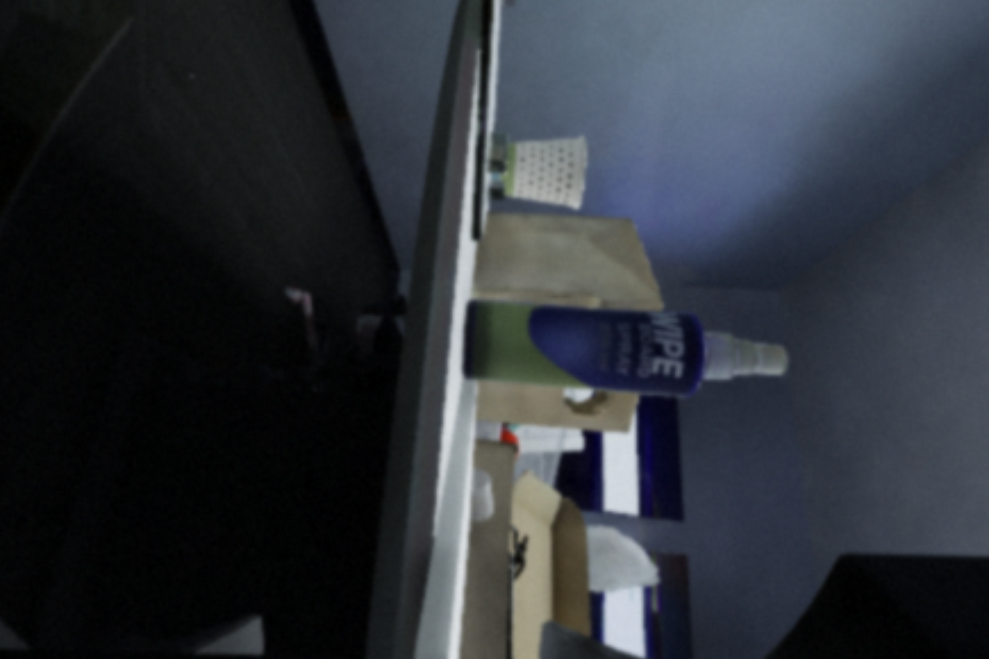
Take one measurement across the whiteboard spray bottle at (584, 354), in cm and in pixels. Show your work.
Physical size ≈ 4.7 cm
Edges: (582, 388), (587, 309)
Apparent size = √((587 − 582)² + (388 − 309)²) = 79 px
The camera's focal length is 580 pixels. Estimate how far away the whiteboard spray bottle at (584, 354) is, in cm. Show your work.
Distance from the camera = focal length × physical size / apparent size = 580 × 4.7 / 79 = 34.5 cm
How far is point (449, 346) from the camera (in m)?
0.24
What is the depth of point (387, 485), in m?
0.26
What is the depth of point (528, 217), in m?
0.54
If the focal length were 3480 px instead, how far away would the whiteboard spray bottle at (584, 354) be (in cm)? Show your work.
Distance from the camera = focal length × physical size / apparent size = 3480 × 4.7 / 79 = 207.0 cm
